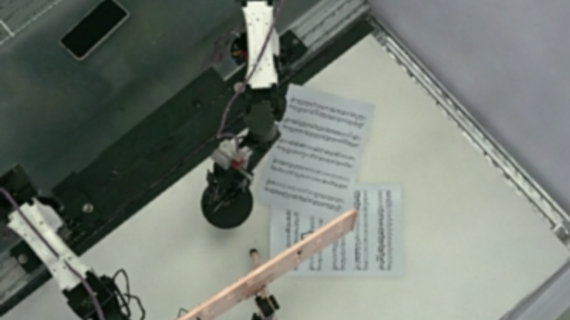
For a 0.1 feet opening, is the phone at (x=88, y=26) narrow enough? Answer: No.
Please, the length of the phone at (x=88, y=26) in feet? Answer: 0.5 feet.
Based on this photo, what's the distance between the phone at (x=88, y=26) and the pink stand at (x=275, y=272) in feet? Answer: 3.2 feet.
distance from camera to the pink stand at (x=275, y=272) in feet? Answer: 5.8 feet.
